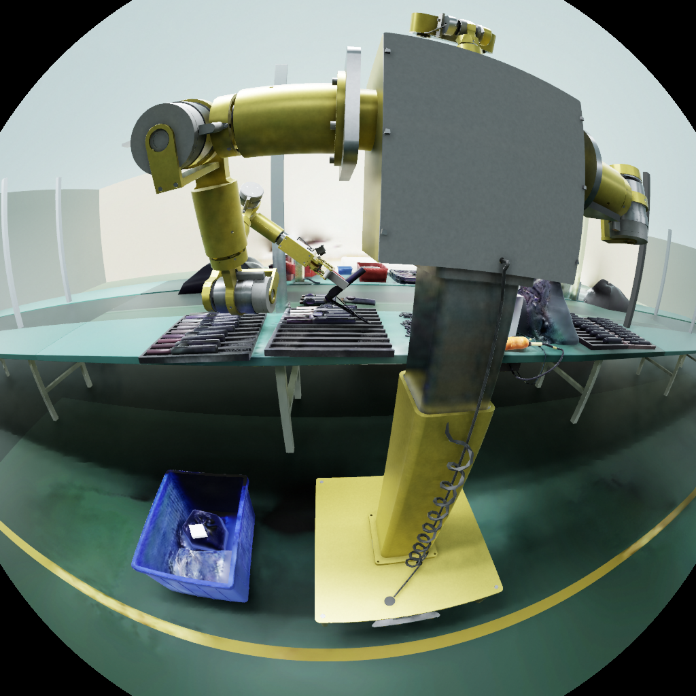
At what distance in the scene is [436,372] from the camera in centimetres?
37.8

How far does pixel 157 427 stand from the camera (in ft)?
4.63

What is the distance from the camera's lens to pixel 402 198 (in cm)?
26.2

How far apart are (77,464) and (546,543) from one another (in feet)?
7.93

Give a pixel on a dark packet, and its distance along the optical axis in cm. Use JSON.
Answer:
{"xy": [199, 535], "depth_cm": 76.7}

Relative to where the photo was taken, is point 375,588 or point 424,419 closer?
point 424,419

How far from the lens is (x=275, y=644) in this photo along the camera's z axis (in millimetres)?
509

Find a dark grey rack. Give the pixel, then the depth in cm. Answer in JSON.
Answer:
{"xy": [316, 344], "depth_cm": 73.3}

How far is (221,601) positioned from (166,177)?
115.6 centimetres

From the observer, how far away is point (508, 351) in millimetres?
769

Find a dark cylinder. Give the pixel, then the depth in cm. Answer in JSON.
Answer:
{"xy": [608, 338], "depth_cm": 80.6}

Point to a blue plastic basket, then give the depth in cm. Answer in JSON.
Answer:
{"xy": [153, 563], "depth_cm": 58.4}

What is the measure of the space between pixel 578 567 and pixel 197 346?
5.323 ft

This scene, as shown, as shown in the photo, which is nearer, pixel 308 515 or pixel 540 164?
pixel 540 164

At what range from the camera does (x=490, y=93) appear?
204mm

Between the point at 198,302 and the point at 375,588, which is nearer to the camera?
the point at 375,588

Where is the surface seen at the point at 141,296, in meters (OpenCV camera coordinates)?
(-1.282, -0.322, 1.402)

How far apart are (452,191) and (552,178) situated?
0.16 m

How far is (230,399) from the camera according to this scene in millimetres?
1750

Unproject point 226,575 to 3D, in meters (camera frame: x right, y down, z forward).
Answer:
(-0.410, 0.769, 0.673)

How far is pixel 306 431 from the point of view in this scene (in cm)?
151.6
